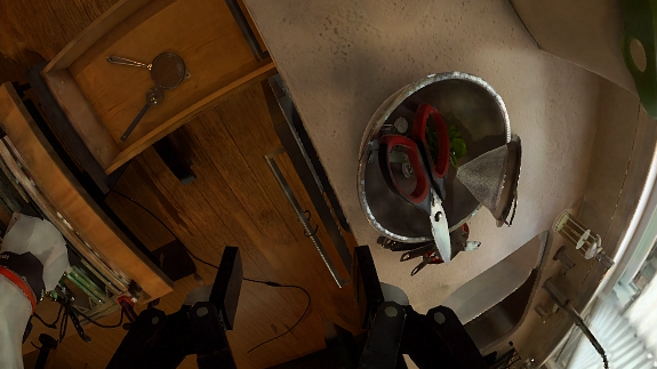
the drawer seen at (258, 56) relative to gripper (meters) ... left by 0.05, then up by 0.08, then forward by 0.25
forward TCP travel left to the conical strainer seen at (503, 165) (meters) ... 0.10
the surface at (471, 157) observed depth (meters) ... 0.33
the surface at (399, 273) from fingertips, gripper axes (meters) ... right by 0.17, then down by 0.25, then forward by 0.22
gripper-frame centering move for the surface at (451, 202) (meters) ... right by 0.20, then down by 0.08
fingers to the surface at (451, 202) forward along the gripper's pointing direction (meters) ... 0.18
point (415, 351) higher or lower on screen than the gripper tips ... lower
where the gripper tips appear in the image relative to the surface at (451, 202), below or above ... below
